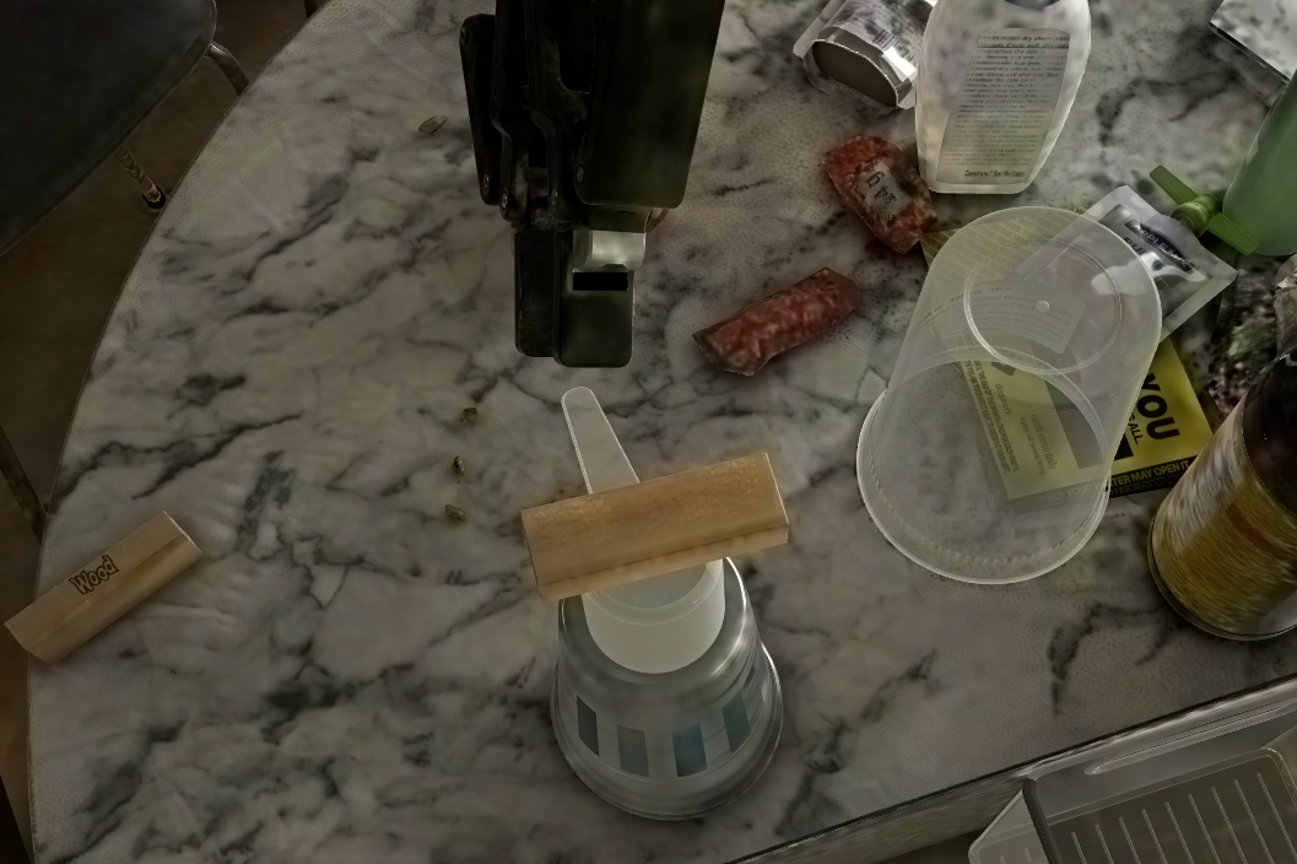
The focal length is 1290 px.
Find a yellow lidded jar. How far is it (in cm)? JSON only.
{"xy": [1266, 487], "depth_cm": 46.2}
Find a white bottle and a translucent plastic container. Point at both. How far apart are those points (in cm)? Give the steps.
White bottle: at (1005, 86), depth: about 57.4 cm
Translucent plastic container: at (1062, 376), depth: about 45.0 cm
Difference across the image: about 14.9 cm
Depth difference = 57.4 - 45.0 = 12.4 cm
Straight-line distance = sqrt(difference across the image^2 + depth difference^2) = sqrt(14.9^2 + 12.4^2) = 19.4 cm
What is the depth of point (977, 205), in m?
0.65
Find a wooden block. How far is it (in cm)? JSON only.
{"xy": [95, 610], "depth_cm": 53.1}
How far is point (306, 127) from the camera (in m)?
0.64
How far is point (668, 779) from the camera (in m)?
0.49
